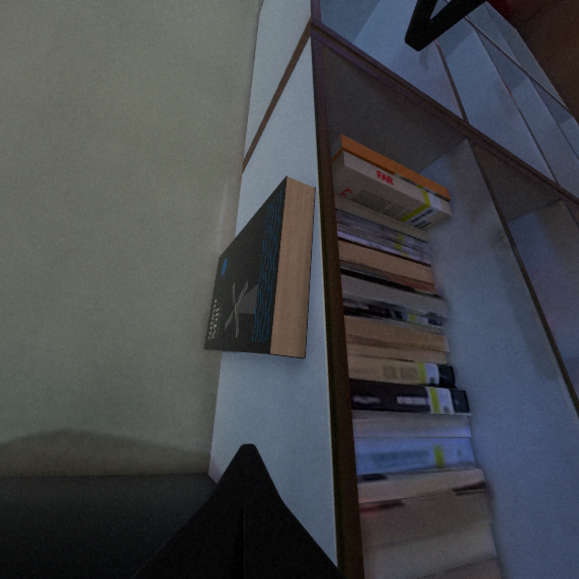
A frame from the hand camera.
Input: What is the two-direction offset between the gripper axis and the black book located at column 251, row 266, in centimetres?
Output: left 0.1 cm; up 5.9 cm
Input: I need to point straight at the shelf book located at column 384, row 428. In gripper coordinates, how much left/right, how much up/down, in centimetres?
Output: right 13.7 cm; down 11.0 cm
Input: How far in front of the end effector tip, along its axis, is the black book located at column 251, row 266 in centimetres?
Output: 15.5 cm
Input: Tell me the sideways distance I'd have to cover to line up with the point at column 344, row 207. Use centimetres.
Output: right 12.9 cm
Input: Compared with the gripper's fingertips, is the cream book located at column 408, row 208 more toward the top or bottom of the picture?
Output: top
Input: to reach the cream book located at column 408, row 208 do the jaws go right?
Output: yes
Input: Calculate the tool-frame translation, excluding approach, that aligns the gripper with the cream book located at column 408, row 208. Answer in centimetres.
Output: right 23.1 cm; up 14.1 cm
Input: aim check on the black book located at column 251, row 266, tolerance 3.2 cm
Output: no
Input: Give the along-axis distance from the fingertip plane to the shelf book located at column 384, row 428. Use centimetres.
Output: 16.9 cm
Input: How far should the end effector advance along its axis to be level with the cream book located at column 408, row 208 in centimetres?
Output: 31.3 cm
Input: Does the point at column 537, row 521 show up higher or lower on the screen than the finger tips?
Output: lower
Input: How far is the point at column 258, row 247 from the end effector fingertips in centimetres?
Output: 16.8 cm
